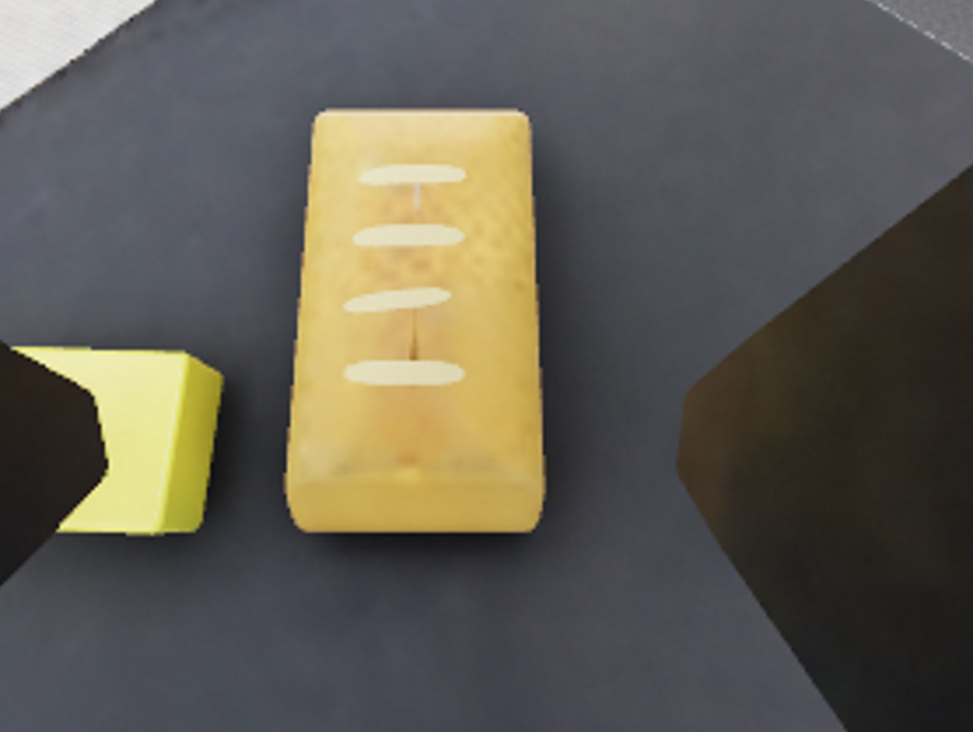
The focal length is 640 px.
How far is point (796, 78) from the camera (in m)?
0.17
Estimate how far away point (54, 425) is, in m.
0.07
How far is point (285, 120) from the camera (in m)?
0.17
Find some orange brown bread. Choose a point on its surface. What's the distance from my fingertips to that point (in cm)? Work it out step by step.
Where the fingertips would meet: at (390, 429), depth ≈ 8.0 cm
Orange brown bread: at (425, 341), depth ≈ 11.7 cm
Forward = object depth - fingertip depth = 11.7 - 8.0 = 3.7 cm
Right of the fingertips ≈ 0.3 cm
Down from the fingertips ≈ -0.9 cm
Straight-line distance = √(forward² + right² + down²) = √(3.7² + 0.3² + (-0.9)²) = 3.8 cm
